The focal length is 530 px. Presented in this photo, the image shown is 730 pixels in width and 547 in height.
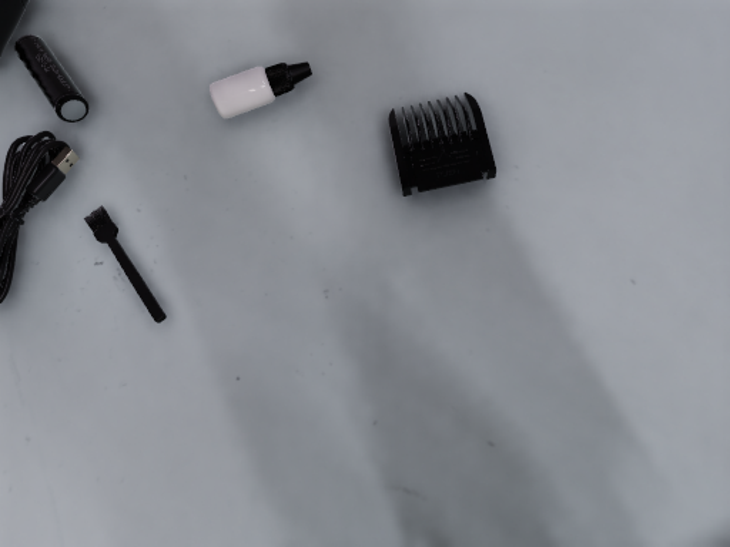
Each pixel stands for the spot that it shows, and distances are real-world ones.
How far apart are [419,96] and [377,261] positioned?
99 millimetres

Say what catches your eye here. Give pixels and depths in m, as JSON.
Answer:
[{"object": "small black cleaning brush", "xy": [104, 221], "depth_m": 0.288}, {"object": "small white oil bottle", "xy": [227, 94], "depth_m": 0.287}, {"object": "black guide comb", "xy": [421, 170], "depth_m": 0.261}, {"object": "black coiled cable", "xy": [40, 185], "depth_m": 0.286}, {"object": "black cylindrical battery", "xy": [36, 53], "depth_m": 0.321}]

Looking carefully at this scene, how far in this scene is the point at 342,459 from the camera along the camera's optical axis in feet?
0.752

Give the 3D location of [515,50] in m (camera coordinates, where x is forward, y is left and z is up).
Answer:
(0.292, -0.082, 0.122)

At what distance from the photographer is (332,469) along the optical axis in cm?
22.8

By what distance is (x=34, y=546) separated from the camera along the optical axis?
23.6cm

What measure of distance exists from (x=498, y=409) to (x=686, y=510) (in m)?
0.077

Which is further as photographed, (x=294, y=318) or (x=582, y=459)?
(x=294, y=318)

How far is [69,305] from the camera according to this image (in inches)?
10.90

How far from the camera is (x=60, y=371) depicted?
0.264 metres

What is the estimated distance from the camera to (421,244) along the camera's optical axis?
259mm

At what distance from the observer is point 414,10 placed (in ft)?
1.027

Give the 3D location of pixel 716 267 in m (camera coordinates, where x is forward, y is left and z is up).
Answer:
(0.235, -0.154, 0.003)

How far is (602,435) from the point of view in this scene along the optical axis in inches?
8.56

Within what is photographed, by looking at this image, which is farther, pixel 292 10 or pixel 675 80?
pixel 292 10

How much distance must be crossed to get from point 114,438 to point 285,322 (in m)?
0.095

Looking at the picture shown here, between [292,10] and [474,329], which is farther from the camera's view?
[292,10]

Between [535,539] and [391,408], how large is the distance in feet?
0.247
